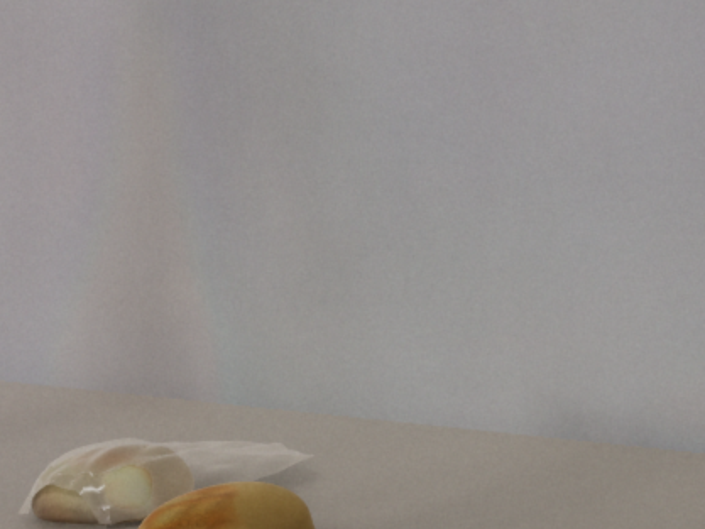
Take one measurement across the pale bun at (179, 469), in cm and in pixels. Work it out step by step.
Real span ≈ 16.4 cm
Edge pixels: (25, 499), (290, 449)
Span in pixels = √((290 - 25)² + (499 - 449)²) = 270 px
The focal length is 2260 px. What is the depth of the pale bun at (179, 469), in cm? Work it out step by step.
Distance = focal length × real span / span in pixels = 2260 × 16.4 / 270 = 137.3 cm
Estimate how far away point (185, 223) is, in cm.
165.1
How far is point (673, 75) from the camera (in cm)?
125.8
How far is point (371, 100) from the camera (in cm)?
146.0
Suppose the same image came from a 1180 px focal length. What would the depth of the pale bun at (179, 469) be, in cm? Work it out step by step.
Distance = focal length × real span / span in pixels = 1180 × 16.4 / 270 = 71.7 cm
